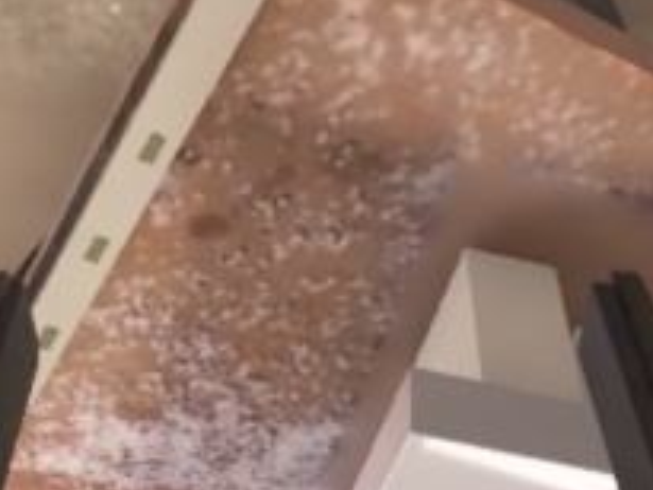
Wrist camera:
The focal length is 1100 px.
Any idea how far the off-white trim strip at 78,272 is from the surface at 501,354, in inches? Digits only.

4.4

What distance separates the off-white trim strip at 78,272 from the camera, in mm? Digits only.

294

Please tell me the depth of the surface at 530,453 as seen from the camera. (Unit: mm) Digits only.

222

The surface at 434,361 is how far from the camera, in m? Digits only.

0.302

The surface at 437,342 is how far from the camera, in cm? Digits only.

30.3

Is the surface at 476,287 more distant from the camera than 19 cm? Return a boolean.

True

